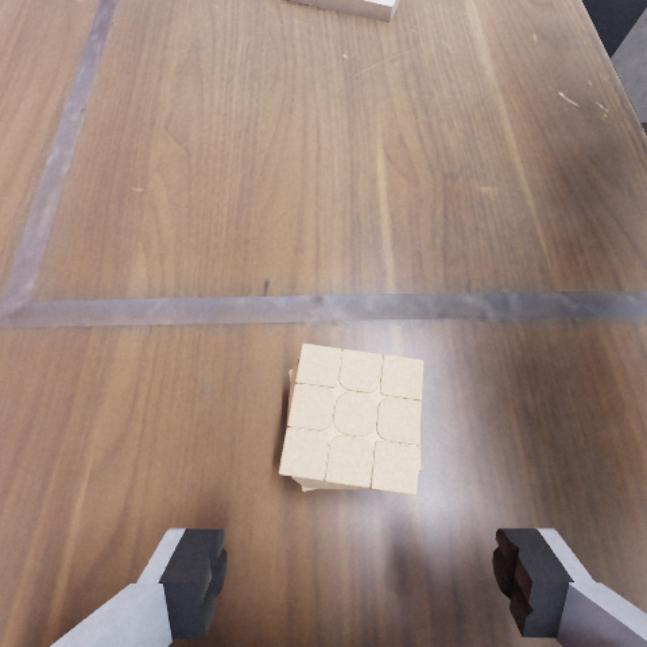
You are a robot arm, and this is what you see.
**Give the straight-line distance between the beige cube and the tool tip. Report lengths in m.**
0.042 m

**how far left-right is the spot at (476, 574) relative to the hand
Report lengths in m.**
0.062 m right

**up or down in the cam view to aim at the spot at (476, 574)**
Down

